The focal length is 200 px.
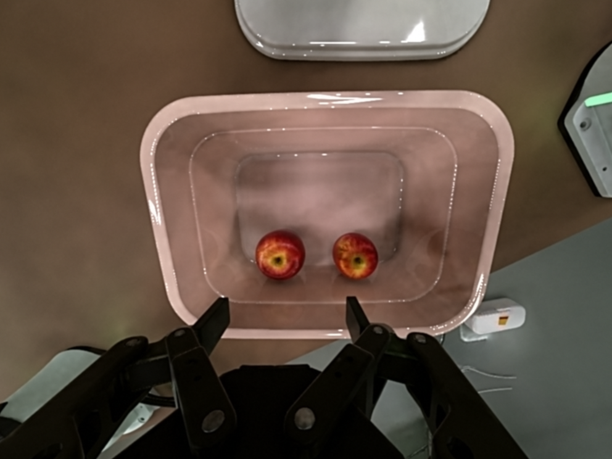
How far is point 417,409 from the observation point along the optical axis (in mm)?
1337

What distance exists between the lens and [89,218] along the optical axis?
1.122 feet

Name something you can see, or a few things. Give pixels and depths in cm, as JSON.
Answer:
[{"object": "apple", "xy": [275, 260], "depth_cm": 28.1}, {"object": "white box", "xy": [496, 313], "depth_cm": 106.0}]

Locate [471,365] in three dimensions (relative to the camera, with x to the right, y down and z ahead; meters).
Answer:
(1.067, 0.878, 1.246)

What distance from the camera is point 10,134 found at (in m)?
0.32

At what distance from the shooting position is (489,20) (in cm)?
26.5

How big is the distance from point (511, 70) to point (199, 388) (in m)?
0.48

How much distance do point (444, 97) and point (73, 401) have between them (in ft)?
0.88

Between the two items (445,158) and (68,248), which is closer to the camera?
(445,158)

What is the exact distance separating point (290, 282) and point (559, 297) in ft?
5.73

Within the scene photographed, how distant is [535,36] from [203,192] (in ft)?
1.61

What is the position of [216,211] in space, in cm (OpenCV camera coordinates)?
(-12.2, -2.4, 27.1)

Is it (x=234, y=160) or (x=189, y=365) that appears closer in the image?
(x=189, y=365)

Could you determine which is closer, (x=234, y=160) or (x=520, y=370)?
(x=234, y=160)

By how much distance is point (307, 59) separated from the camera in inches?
10.91

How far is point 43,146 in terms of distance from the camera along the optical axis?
318 millimetres

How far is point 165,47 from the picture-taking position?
283 mm

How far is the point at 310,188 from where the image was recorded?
0.32m
